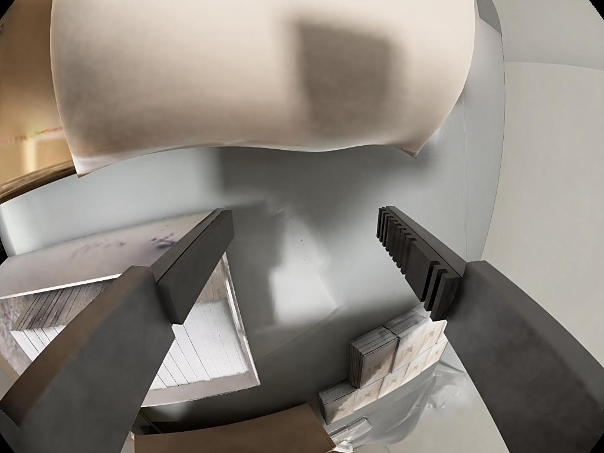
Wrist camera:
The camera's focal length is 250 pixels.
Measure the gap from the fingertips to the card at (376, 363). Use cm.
27.3

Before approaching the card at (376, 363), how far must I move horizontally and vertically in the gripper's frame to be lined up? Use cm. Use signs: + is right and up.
(9.5, -23.1)

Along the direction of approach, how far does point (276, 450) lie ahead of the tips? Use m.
0.024

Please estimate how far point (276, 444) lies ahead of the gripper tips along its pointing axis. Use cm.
3.3

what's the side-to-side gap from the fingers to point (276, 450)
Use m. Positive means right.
-0.034

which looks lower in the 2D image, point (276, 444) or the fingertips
point (276, 444)

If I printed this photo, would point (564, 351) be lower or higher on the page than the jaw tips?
lower

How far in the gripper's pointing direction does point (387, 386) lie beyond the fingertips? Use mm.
138

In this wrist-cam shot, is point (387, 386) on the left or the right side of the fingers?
right

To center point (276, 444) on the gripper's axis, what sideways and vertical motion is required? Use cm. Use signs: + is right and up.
(-3.4, -31.3)

